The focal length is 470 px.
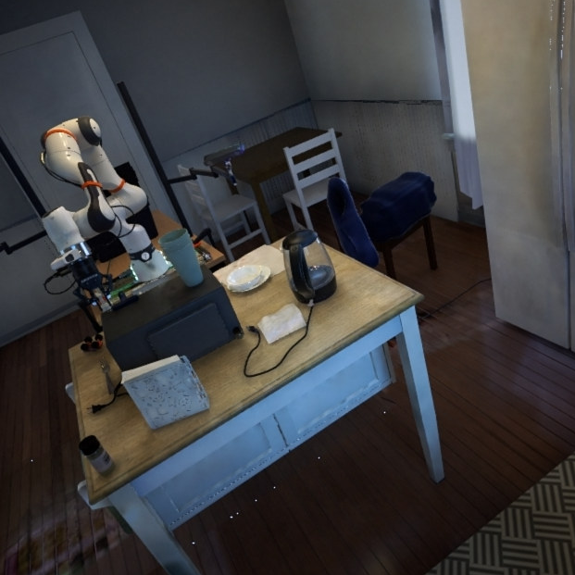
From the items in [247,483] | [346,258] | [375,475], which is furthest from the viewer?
[247,483]

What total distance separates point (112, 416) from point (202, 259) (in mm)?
952

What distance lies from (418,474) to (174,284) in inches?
49.16

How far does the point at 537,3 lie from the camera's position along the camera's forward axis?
147.8cm

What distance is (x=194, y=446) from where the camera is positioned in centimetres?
123.0

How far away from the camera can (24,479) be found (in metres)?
2.609

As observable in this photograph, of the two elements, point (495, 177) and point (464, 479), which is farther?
point (495, 177)

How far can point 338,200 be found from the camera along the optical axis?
233.0cm

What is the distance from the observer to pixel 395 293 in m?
1.425

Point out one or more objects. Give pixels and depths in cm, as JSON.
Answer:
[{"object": "cup", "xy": [167, 239], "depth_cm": 138.8}, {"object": "chair", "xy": [408, 214], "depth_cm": 266.3}, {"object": "glass electric kettle", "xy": [303, 282], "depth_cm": 139.3}, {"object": "white napkin", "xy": [281, 321], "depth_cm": 147.2}]

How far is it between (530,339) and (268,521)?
4.955 feet

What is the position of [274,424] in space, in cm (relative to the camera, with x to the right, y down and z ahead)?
(-4.5, 47.2, 161.3)

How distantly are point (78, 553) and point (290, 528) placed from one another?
0.992 meters

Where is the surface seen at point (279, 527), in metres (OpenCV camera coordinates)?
(-0.034, 0.970, 1.896)

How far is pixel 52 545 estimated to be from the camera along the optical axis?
7.115 ft

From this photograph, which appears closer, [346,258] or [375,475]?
[346,258]

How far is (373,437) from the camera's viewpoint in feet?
6.948

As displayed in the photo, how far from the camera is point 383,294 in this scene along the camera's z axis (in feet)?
4.712
